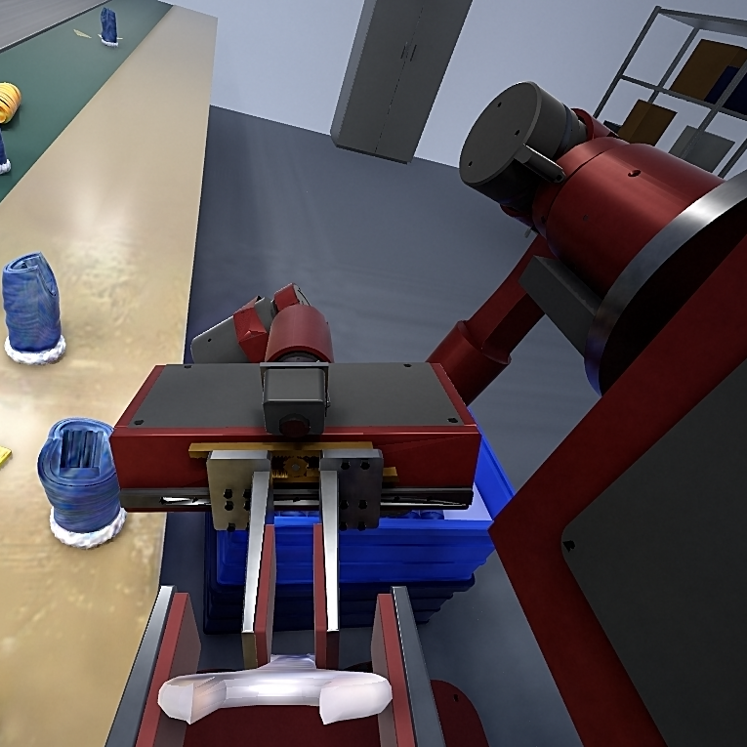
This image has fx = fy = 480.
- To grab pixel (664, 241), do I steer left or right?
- Right, judging by the image.
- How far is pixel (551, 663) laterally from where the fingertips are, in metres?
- It's 0.136 metres right.
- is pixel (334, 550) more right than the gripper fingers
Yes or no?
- Yes.
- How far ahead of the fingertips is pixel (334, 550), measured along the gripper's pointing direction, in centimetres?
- It's 3.7 centimetres.
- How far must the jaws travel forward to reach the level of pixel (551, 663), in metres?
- 0.069 metres ahead.
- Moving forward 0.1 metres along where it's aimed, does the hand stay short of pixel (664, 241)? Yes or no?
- Yes.
